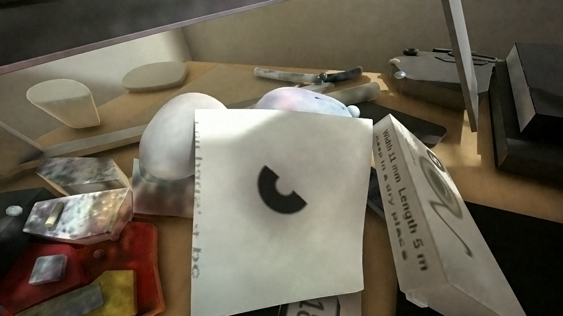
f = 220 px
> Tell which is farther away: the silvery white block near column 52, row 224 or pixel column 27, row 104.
pixel column 27, row 104
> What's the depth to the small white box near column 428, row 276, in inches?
2.4
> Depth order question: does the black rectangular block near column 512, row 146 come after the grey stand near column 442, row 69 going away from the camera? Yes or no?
No.
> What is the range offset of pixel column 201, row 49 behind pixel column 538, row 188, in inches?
14.2
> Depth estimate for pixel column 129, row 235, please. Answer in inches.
4.8
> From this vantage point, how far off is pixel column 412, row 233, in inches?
2.8
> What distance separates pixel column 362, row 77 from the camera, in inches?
10.2
